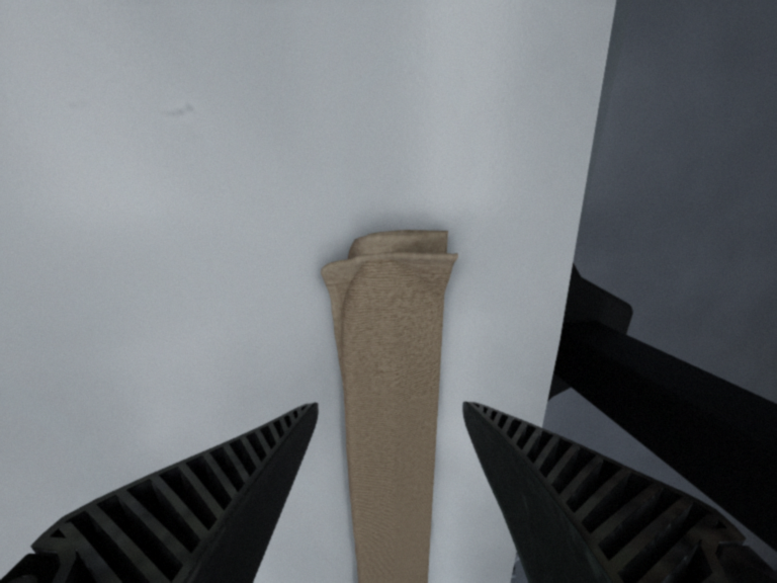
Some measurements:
(1) How much space is there between your fingertips and the long brown towel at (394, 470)? [cm]
Solution: 20.0cm
(2) How much space is there between your fingertips and the surface at (546, 378)? [cm]
Solution: 24.0cm
(3) How much space is there between your fingertips and the surface at (372, 193)? [cm]
Solution: 13.6cm
